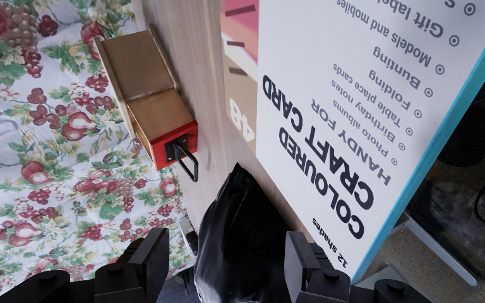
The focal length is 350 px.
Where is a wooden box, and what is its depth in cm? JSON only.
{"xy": [129, 77], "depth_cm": 62.1}
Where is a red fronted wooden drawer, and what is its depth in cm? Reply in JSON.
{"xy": [157, 111], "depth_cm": 61.3}
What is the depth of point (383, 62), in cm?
15.0
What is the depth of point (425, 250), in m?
1.505
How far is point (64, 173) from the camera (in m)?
1.003
